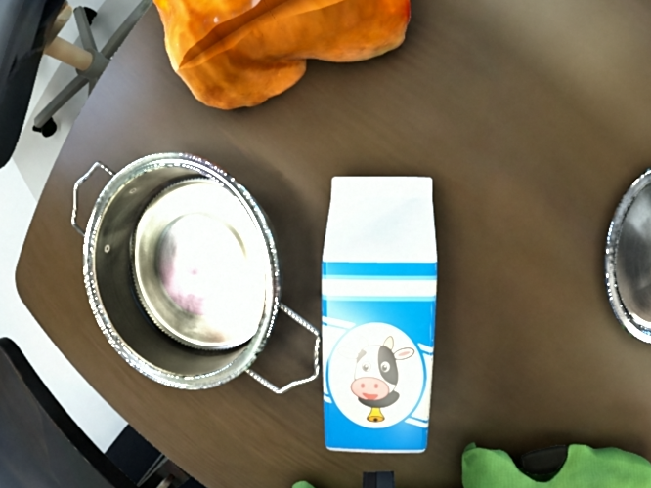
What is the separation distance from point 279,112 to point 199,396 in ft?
0.491

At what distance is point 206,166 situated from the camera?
0.456 feet

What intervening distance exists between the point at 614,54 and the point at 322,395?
0.230m

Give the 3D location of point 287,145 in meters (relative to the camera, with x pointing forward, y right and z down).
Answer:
(0.165, -0.017, -0.044)

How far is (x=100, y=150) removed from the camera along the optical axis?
0.183 metres

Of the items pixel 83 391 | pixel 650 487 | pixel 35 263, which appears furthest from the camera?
pixel 83 391

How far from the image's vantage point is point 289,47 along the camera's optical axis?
0.439 feet

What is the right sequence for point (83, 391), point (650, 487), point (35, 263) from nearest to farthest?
point (650, 487)
point (35, 263)
point (83, 391)

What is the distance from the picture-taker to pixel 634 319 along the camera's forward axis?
141 mm

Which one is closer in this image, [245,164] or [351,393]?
[351,393]

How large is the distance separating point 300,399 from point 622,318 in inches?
6.46

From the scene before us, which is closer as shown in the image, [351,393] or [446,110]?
[351,393]

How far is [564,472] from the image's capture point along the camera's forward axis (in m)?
0.137

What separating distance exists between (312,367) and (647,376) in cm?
18.3

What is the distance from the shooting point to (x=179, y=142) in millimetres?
174

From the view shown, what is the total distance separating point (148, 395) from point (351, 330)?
14.2cm

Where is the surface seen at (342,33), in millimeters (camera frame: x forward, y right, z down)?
(130, 5, -82)

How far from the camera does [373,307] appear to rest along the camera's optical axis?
0.124 metres

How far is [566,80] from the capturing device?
0.140m

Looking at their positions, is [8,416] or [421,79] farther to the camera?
[8,416]

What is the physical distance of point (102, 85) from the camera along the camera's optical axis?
0.181m

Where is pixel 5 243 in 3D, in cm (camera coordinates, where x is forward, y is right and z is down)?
(112.1, -128.1, 1.7)

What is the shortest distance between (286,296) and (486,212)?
0.097 metres
